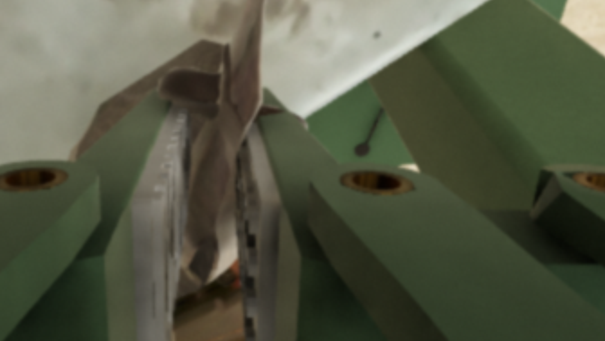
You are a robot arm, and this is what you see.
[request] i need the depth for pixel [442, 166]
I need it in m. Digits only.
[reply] 0.537
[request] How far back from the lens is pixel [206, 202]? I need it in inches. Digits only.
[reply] 4.0
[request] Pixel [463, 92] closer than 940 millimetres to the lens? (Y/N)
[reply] Y.
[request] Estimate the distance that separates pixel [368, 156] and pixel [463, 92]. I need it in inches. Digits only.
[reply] 20.6
